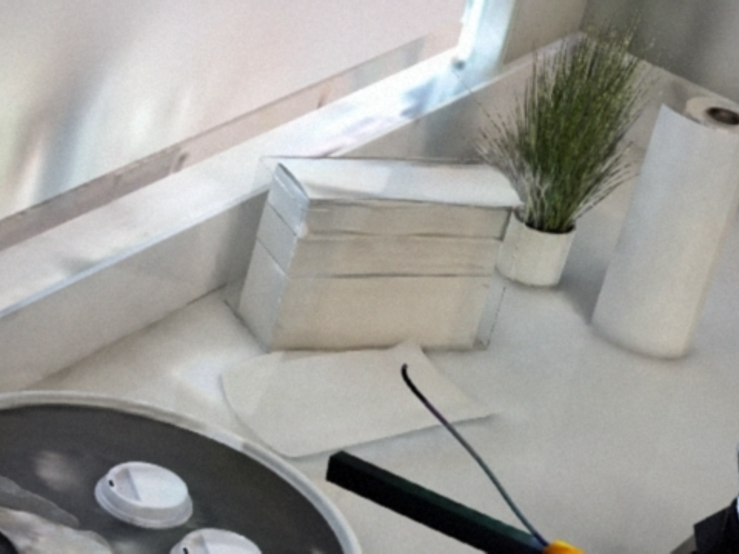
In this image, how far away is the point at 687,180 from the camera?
340.8cm

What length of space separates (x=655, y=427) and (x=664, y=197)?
0.255 m

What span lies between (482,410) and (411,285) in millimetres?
160

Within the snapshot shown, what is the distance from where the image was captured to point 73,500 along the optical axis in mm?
2903

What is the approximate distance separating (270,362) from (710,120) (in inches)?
21.69

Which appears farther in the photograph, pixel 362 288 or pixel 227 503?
pixel 362 288

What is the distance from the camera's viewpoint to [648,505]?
10.519 feet

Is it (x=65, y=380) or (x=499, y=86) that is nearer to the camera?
(x=65, y=380)

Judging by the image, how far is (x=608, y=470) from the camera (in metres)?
3.251

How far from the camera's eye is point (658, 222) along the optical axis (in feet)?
11.281

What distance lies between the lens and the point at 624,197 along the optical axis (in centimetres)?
386.0

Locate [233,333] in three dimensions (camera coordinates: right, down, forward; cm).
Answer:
(-14.3, 5.9, 331.1)

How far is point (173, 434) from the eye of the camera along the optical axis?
3.053m

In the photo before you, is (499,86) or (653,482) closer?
(653,482)

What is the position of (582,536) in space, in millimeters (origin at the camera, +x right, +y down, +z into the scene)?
(210, 256, 3120)

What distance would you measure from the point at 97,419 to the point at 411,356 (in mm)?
438

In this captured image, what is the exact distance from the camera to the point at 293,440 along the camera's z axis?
3140 millimetres

